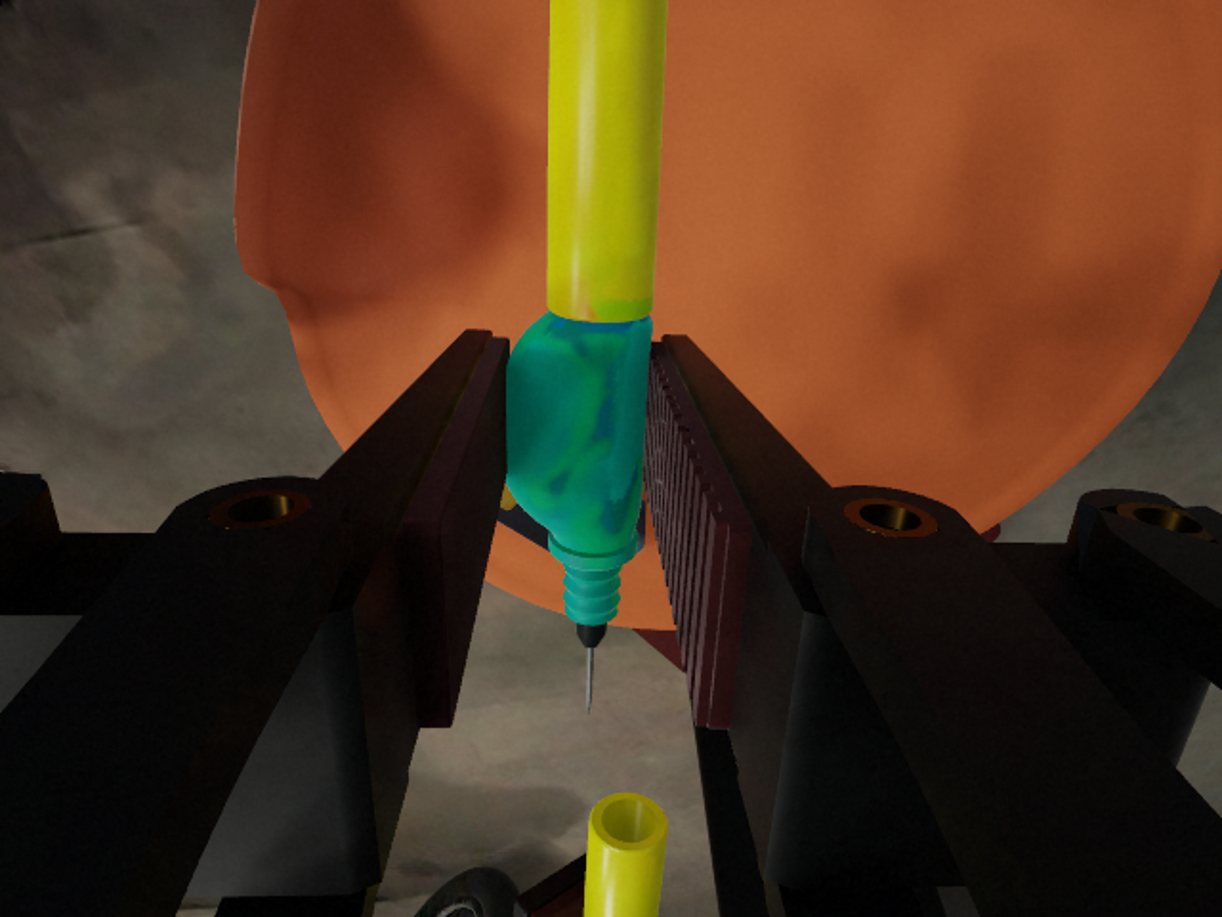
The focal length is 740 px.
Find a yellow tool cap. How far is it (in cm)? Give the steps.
Position in the image: (636, 847)
Edge pixels: (586, 853), (664, 858)
Size in the image = √((664 - 586)² + (858 - 853)²) = 78 px
True size ≈ 1.6 cm
Distance from the camera = focal length · true size / size in the image = 740 · 1.6 / 78 = 15.2 cm
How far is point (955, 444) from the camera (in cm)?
27.2
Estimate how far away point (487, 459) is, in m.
0.09
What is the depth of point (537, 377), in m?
0.11
